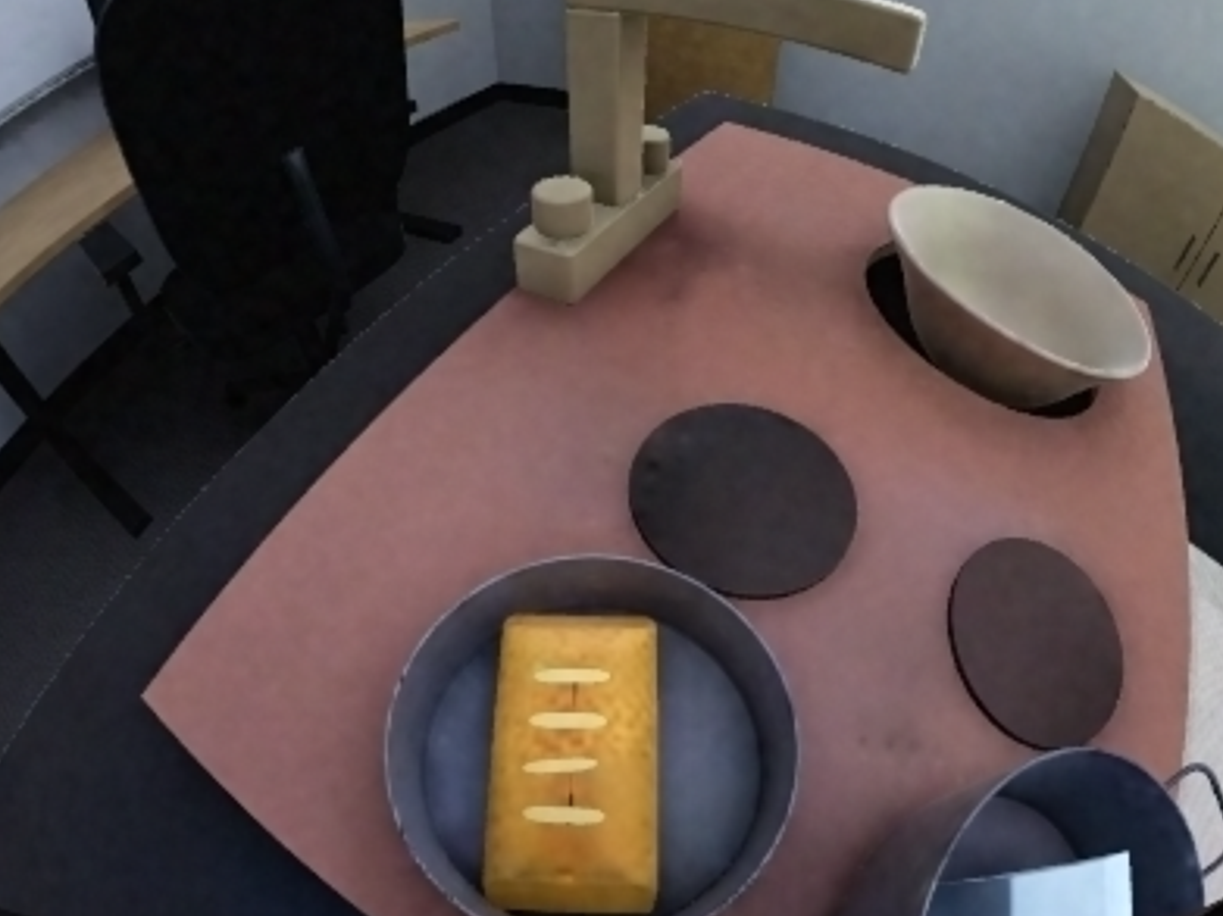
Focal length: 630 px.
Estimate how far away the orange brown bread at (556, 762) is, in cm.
17.9
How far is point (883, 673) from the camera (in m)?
0.213
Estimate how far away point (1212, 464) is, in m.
0.321
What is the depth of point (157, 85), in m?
0.498
